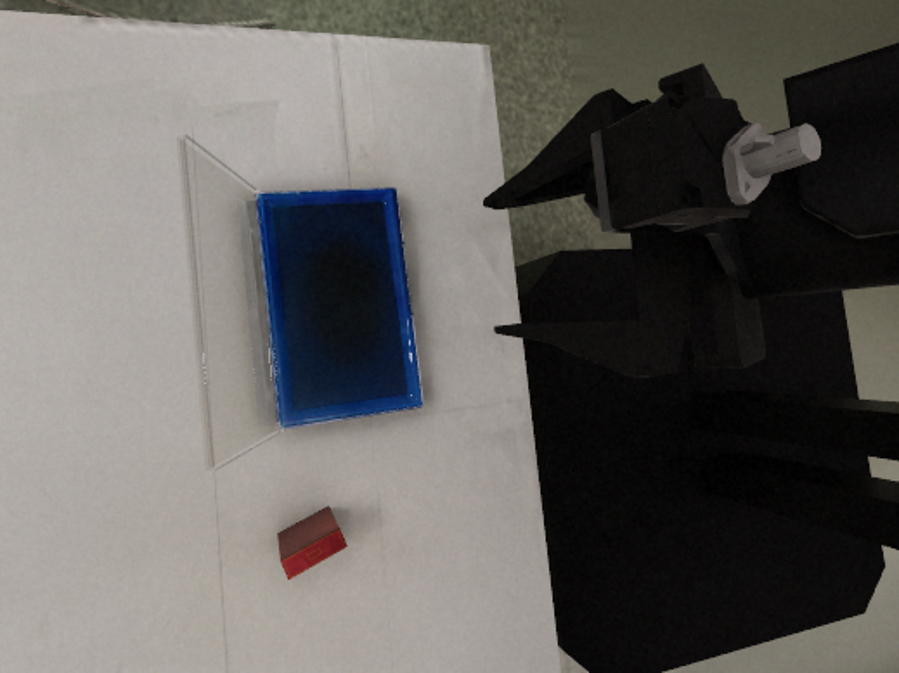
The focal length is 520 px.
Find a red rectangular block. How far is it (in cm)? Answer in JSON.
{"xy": [295, 551], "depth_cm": 25.6}
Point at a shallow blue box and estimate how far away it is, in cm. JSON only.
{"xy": [310, 334], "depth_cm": 29.4}
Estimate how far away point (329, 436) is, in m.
0.307
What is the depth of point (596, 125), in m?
0.191
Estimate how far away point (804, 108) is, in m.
0.155
